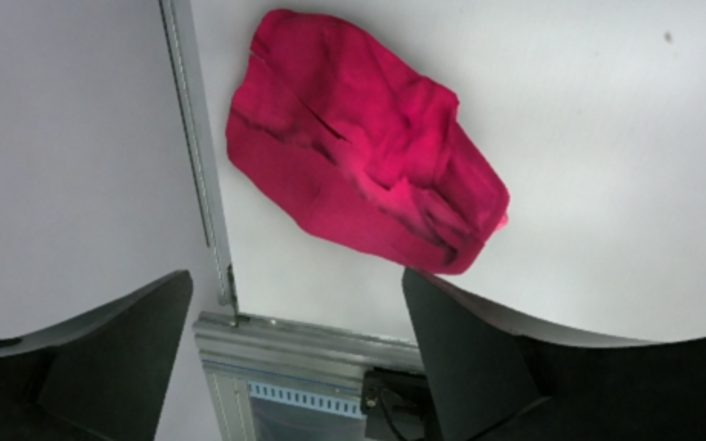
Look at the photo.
Compute the depth of the spot at pixel (398, 343) in camera coordinates. Use cm.
Around 40.2 centimetres
distance from camera to the spot at pixel (470, 92) (cm)?
Around 25.8 centimetres
How far from the camera would you say the spot at pixel (559, 296) is (cm)?
Around 33.0 centimetres
How much extra distance from the camera does the spot at pixel (258, 348) have compared with the spot at pixel (654, 115) (cm)?
Around 15.7 centimetres
The spot at pixel (250, 349) is how far from the camera (cm)?
Around 41.6 centimetres
